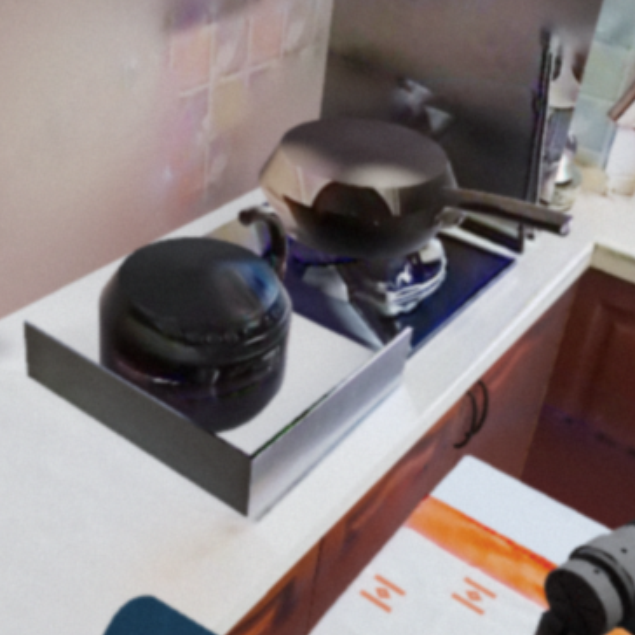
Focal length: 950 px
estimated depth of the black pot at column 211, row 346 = 1.11 meters
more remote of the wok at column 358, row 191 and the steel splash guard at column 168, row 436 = the wok
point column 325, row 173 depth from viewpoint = 1.39 meters
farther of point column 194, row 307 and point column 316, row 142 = point column 316, row 142
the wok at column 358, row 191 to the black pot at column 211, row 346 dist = 0.38 meters
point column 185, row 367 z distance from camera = 1.12 meters
